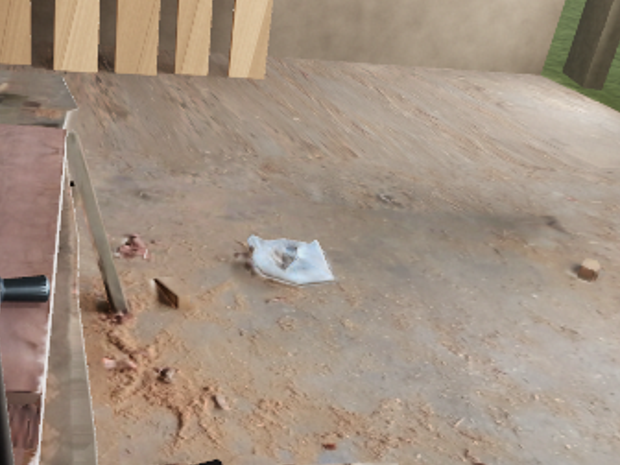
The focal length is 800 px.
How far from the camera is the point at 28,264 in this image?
781mm

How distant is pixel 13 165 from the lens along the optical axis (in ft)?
3.324

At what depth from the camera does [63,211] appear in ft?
3.347

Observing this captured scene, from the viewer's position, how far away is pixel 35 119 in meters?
1.331

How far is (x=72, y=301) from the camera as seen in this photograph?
0.821m

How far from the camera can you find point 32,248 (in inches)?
32.08

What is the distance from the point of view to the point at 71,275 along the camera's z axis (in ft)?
2.856

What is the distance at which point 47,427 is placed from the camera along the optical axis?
0.634 meters

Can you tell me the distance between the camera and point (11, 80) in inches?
59.53

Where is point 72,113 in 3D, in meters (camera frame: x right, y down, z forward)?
(-0.424, -0.213, 1.412)
